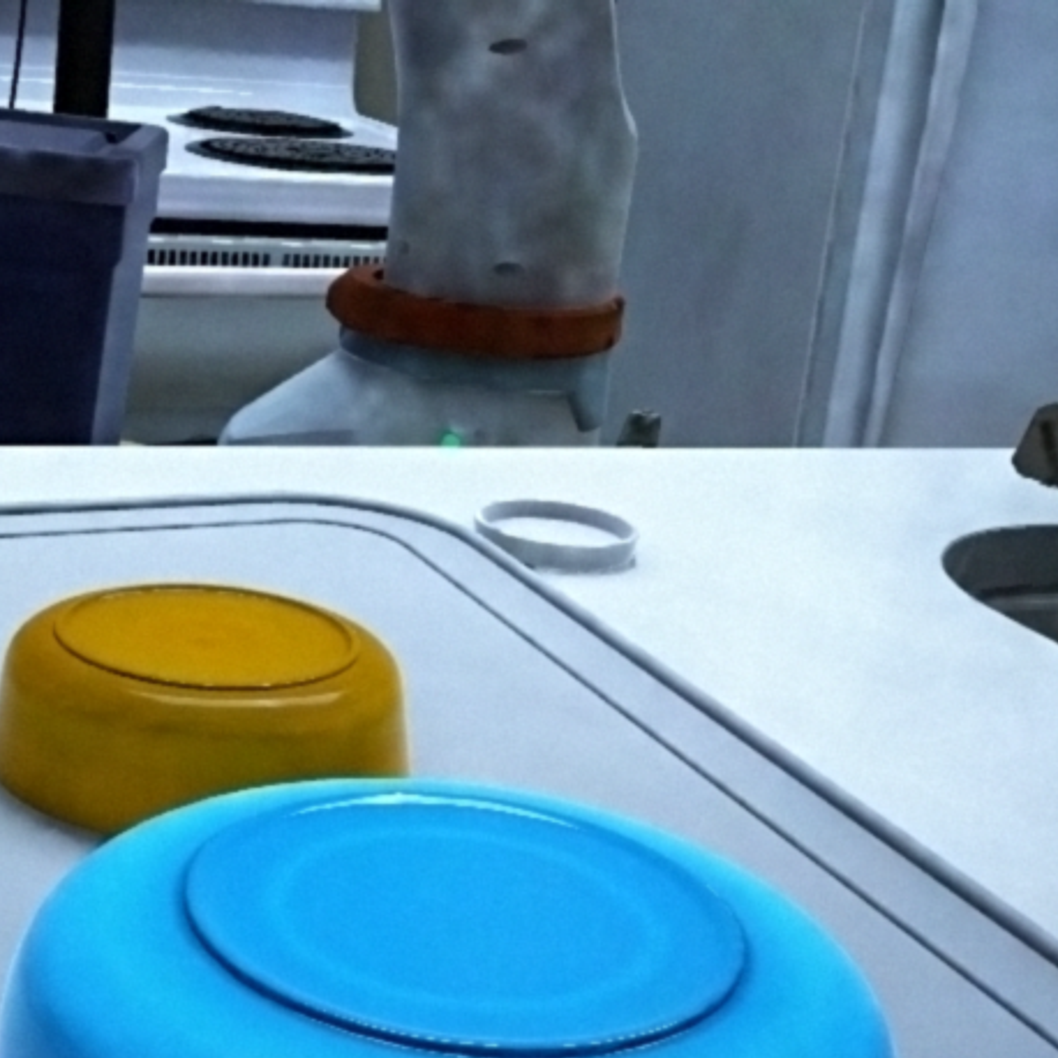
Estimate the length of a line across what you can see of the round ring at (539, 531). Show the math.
Physical size ≈ 4.3 cm
Edges: (473, 522), (637, 545)
Size in the image = √((637 - 473)² + (545 - 522)²) = 166 px
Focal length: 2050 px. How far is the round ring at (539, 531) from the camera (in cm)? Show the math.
Depth = focal length · physical size / size in the image = 2050 · 4.3 / 166 = 53.1 cm
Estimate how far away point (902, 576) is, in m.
0.544
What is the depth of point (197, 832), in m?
0.252
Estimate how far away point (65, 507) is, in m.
0.517
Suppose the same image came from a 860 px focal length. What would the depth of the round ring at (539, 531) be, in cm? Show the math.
Depth = focal length · physical size / size in the image = 860 · 4.3 / 166 = 22.3 cm
